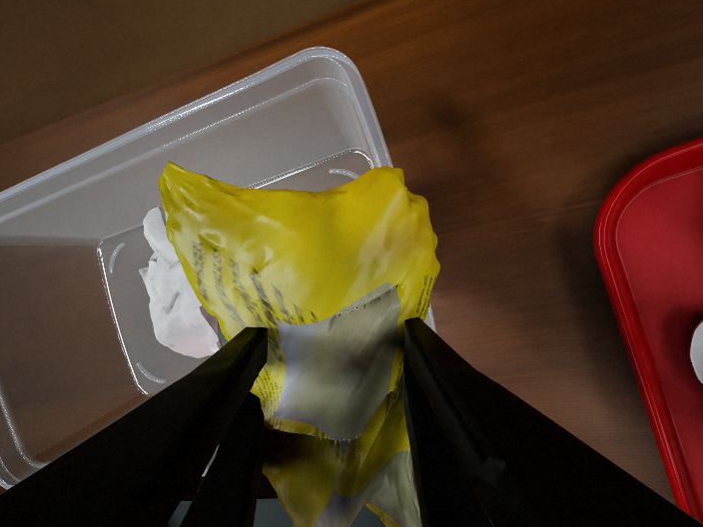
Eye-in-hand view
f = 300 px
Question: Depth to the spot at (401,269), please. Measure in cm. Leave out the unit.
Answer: 8.3

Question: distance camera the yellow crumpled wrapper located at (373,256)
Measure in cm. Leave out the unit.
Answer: 8.1

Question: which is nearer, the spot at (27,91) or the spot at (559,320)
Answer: spot at (559,320)

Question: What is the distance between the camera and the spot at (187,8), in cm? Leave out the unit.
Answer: 20.0

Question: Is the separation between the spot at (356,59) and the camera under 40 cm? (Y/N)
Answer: Y

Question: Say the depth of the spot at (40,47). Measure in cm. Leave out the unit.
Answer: 21.0

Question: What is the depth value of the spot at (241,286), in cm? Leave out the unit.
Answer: 8.4

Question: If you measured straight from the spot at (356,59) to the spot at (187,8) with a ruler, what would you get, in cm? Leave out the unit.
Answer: 11.5

